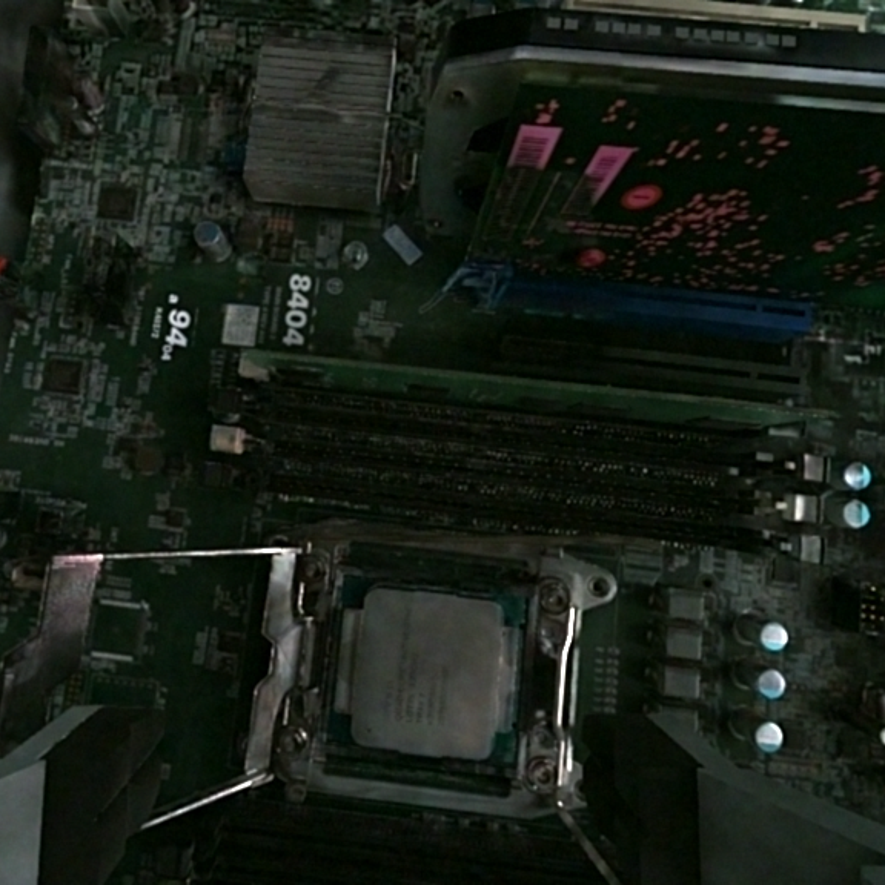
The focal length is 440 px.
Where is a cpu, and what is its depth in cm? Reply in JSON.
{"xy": [381, 693], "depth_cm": 12.0}
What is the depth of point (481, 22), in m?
0.073
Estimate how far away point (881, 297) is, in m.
0.116
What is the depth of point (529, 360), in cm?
12.5
